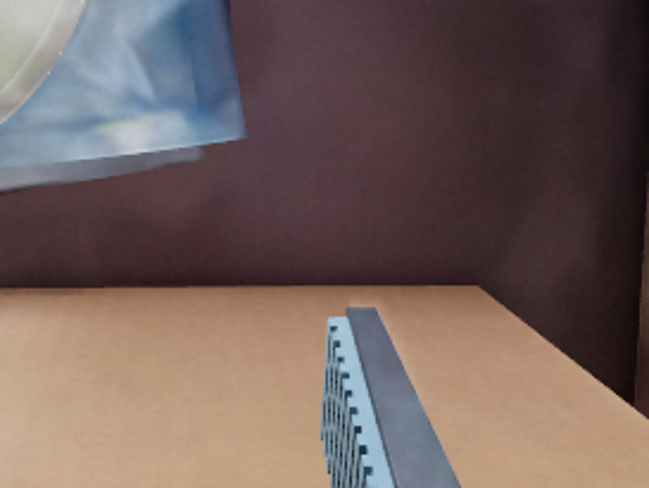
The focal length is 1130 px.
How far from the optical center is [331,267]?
1.298ft

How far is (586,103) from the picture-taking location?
0.397 metres

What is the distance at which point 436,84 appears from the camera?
38.9 centimetres

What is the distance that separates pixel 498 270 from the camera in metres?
0.404

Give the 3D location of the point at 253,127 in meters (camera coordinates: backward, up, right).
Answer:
(-0.383, 0.040, -0.025)

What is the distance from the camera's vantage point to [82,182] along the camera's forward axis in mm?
378

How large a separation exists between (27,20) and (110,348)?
0.352ft

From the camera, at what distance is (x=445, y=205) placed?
397 millimetres

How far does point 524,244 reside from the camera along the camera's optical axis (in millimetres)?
403

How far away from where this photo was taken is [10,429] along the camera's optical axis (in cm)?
24.2

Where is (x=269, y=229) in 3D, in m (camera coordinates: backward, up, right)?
(-0.390, 0.005, -0.019)

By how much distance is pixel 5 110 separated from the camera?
0.345 metres

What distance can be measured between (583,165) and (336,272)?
9.2 centimetres

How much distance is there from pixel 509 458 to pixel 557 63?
19.2 centimetres

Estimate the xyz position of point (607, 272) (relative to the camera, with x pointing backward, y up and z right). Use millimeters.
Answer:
(-409, -10, 97)
